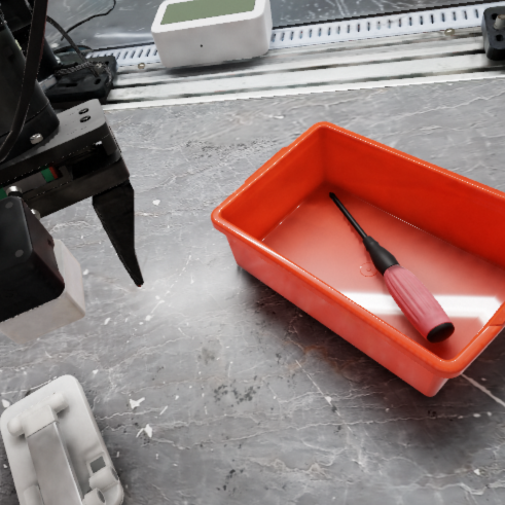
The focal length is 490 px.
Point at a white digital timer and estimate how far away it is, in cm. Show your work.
Position in the image: (219, 12)
Edges: (151, 34), (271, 18)
Size in pixels = √((271 - 151)² + (34 - 18)²) = 121 px
Actual size ≈ 13.9 cm
Depth = focal length · actual size / size in pixels = 490 · 13.9 / 121 = 56.3 cm
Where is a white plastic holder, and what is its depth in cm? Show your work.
Position in the image: (44, 456)
Edges: (13, 481), (104, 444)
Size in pixels = √((104 - 13)² + (481 - 444)²) = 98 px
Actual size ≈ 6.8 cm
Depth = focal length · actual size / size in pixels = 490 · 6.8 / 98 = 34.0 cm
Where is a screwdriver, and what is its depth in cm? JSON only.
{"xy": [423, 316], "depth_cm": 32.4}
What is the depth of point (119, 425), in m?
0.359
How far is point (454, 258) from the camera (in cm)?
36.7
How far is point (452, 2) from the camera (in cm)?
54.4
